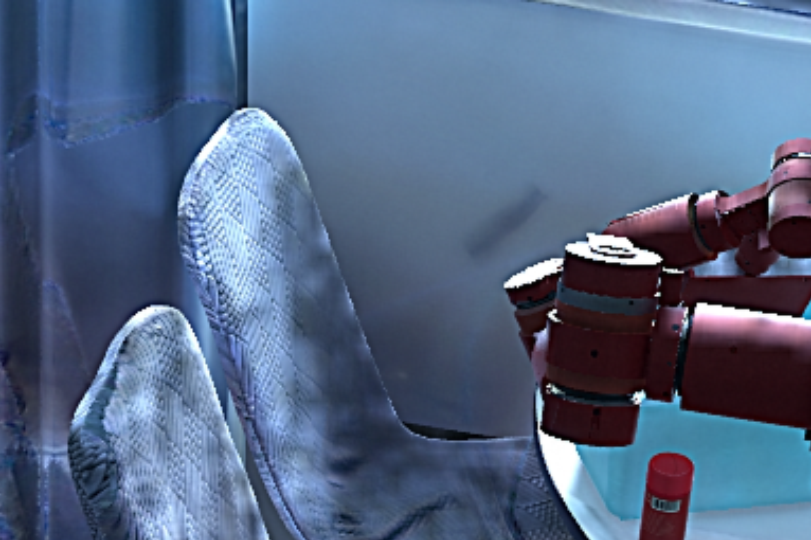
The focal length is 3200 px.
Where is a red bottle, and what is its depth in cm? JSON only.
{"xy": [655, 532], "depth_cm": 331.9}
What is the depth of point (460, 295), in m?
4.140
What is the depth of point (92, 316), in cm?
404.2
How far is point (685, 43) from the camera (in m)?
3.876
